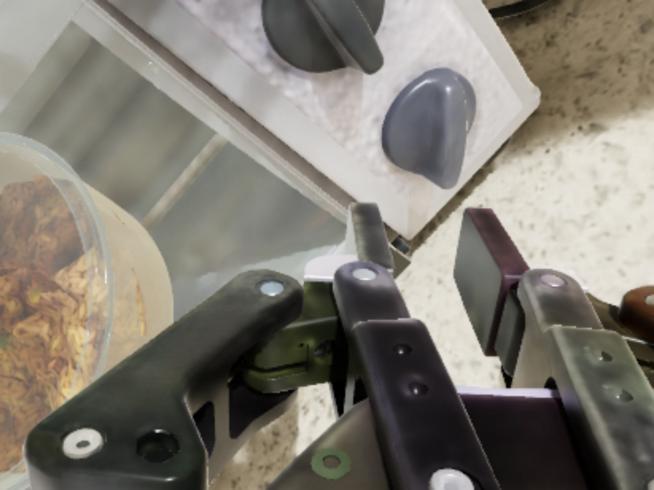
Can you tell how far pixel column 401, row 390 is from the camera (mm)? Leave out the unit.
90
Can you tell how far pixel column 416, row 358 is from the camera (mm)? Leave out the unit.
97
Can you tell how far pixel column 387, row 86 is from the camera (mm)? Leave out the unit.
214
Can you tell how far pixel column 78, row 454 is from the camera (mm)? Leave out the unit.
80
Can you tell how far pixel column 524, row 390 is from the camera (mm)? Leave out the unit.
102
